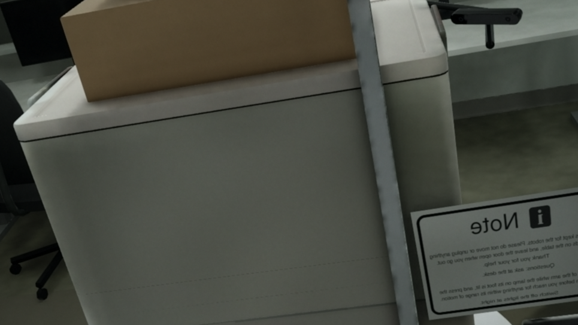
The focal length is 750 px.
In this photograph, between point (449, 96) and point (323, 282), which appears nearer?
point (449, 96)

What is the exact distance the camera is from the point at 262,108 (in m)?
0.781

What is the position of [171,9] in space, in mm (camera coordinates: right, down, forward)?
(-122, -160, 785)

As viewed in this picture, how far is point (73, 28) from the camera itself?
2.635 ft

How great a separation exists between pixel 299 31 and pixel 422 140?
0.562 ft

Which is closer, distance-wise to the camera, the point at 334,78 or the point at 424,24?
the point at 334,78

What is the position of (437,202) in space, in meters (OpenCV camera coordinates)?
(0.161, 0.043, 0.813)

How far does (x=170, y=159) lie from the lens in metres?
0.814

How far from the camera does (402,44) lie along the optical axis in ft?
2.649

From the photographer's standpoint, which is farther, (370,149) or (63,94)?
(63,94)

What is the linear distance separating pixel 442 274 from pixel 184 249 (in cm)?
29.2

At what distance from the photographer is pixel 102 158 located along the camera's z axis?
819 mm

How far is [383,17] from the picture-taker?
925 mm

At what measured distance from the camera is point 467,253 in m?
0.811

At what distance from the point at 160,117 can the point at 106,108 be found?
0.060 metres

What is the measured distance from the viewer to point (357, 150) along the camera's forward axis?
2.602 ft

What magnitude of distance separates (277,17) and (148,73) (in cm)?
15.6
